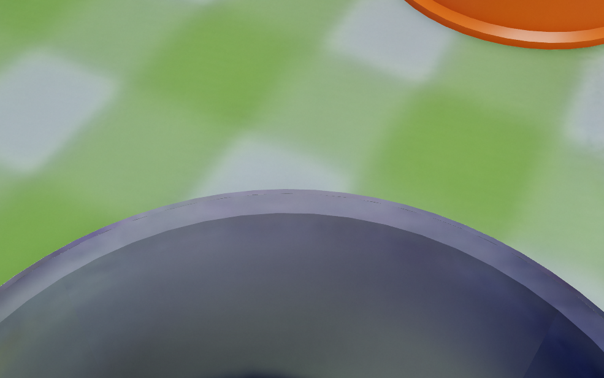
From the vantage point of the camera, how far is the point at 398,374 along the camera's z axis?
11.0 centimetres

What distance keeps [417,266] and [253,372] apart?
0.131ft

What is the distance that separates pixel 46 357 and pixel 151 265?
0.053ft

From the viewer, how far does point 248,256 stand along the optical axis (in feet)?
0.305

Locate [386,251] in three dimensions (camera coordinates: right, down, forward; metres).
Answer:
(0.010, 0.008, 0.090)

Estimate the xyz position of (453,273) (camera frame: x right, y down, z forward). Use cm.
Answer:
(1.8, 1.0, 8.7)

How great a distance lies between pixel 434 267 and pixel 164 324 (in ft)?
0.121

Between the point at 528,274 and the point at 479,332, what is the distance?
0.013 meters

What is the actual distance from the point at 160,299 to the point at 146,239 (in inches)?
0.50

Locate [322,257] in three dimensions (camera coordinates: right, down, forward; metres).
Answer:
(0.003, 0.009, 0.093)

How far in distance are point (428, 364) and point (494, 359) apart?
0.013 metres

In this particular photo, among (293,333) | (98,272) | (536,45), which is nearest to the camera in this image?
(98,272)

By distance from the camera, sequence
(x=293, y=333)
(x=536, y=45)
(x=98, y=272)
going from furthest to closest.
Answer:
(x=536, y=45)
(x=293, y=333)
(x=98, y=272)

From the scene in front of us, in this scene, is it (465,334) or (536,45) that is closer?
(465,334)

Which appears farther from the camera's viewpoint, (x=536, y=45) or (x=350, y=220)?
(x=536, y=45)

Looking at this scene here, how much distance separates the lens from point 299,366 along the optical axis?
11.6cm

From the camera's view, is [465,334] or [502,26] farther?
[502,26]

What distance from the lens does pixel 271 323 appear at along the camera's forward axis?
0.106 metres

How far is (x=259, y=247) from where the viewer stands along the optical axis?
92 millimetres

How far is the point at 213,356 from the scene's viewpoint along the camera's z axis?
0.360 feet

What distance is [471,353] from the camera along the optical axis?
0.314 ft

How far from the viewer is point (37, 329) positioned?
0.082 meters

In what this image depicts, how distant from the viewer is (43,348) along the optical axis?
85mm
